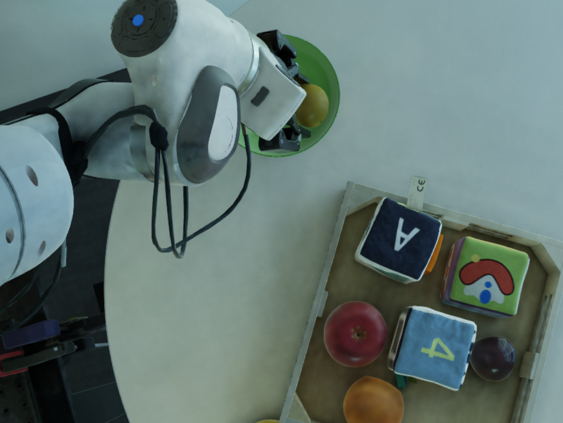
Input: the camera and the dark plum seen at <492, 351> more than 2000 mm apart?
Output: no
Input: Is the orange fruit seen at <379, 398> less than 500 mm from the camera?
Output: no
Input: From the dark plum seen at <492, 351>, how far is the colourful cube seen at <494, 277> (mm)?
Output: 92
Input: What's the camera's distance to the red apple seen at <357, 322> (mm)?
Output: 936
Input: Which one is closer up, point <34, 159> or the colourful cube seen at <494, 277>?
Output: point <34, 159>
